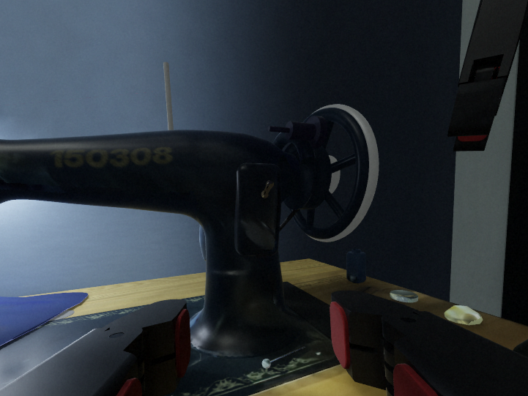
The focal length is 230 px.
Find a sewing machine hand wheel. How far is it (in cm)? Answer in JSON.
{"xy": [326, 178], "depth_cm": 21.2}
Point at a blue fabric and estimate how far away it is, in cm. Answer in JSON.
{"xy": [28, 313], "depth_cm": 25.1}
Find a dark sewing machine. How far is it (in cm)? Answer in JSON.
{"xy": [187, 179], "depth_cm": 17.0}
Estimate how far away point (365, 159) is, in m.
0.186
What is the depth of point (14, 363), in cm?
17.7
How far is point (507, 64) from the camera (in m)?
0.240
